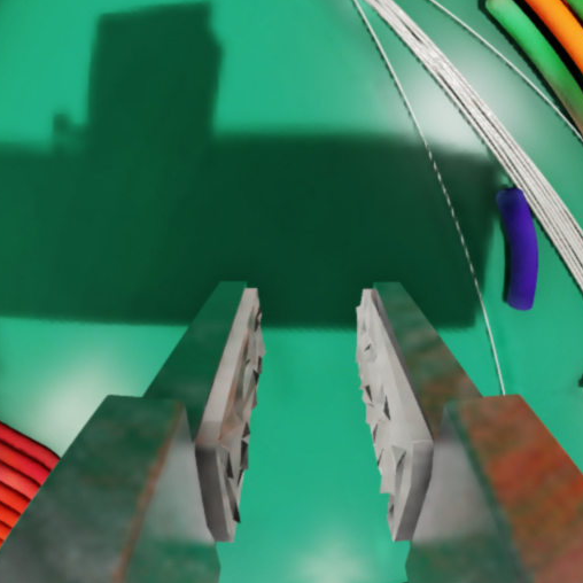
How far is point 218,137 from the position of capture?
3.69 inches

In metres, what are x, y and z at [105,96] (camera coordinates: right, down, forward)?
(-0.045, -0.045, 0.090)

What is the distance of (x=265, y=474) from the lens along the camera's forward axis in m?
0.137

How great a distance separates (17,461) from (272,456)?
9.5 cm

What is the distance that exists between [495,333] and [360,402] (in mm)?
43

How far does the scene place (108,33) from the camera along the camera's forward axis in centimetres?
8.4

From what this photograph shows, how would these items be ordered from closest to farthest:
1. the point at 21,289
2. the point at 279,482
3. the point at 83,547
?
the point at 83,547
the point at 21,289
the point at 279,482

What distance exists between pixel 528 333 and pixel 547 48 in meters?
0.075

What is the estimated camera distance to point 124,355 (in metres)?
0.120

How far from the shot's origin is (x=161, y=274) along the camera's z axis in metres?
0.109

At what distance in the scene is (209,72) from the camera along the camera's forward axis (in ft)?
0.287

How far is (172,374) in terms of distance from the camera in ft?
0.152

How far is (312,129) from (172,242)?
4.3 centimetres

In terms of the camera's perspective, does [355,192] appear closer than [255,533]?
Yes

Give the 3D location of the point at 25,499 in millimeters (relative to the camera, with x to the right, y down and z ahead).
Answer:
(-98, 76, 128)

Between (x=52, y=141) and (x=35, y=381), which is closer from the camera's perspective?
(x=52, y=141)

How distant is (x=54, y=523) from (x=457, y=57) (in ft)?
0.338

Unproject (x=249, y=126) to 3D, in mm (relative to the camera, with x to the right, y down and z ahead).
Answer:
(-10, -36, 92)

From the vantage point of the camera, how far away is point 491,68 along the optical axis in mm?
83

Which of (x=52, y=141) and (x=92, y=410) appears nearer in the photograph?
(x=52, y=141)

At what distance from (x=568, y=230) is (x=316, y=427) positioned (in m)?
0.090

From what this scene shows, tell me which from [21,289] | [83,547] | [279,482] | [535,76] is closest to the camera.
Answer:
[83,547]

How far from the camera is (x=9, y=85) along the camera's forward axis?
8.9 cm
